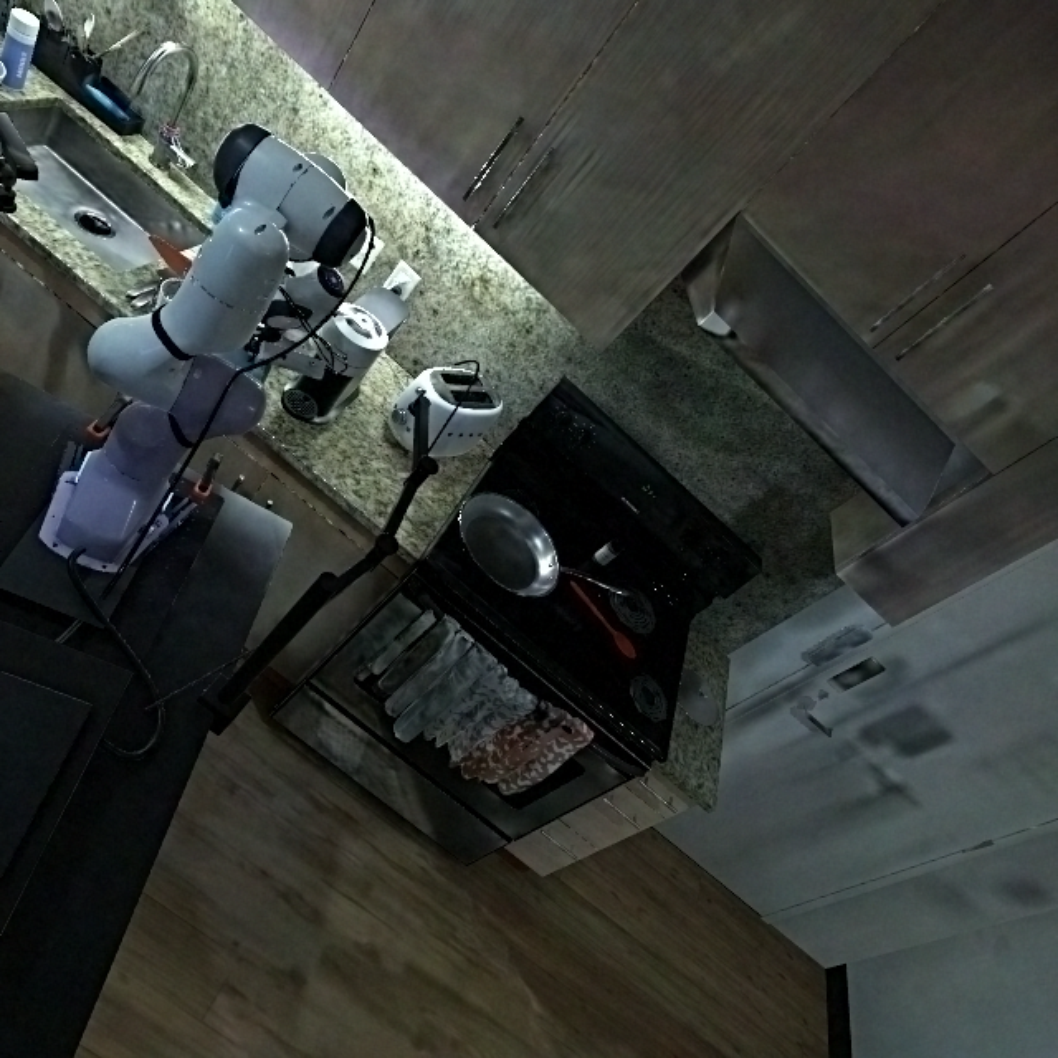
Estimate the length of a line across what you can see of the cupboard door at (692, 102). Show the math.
True size ≈ 39.9 cm
Opposite edges: (618, 29), (771, 178)
Size in pixels = √((771 − 618)² + (178 − 29)²) = 214 px
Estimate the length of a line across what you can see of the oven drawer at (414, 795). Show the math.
True size ≈ 78.3 cm
Opposite edges: (287, 697), (489, 854)
Size in pixels = √((489 − 287)² + (854 − 697)²) = 256 px
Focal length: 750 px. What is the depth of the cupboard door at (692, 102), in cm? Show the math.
Depth = focal length × true size ÷ size in pixels = 750 × 39.9 ÷ 214 = 139.8 cm
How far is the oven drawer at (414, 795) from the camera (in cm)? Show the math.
Depth = focal length × true size ÷ size in pixels = 750 × 78.3 ÷ 256 = 229.4 cm
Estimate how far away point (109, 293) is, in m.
1.701
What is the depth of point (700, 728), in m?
2.169
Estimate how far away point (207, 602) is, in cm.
139.8
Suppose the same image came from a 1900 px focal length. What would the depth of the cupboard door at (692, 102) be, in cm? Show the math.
Depth = focal length × true size ÷ size in pixels = 1900 × 39.9 ÷ 214 = 354.3 cm
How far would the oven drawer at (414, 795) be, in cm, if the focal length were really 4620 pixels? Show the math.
Depth = focal length × true size ÷ size in pixels = 4620 × 78.3 ÷ 256 = 1413.1 cm
